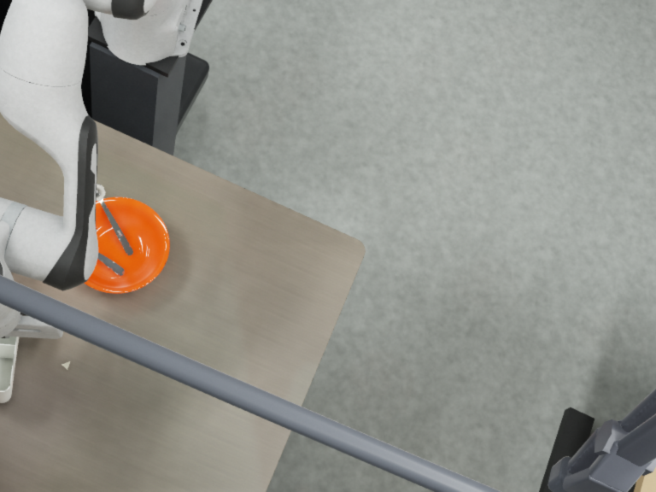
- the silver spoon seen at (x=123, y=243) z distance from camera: 1.8 m
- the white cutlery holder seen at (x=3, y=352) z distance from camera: 1.7 m
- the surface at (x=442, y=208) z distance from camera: 2.8 m
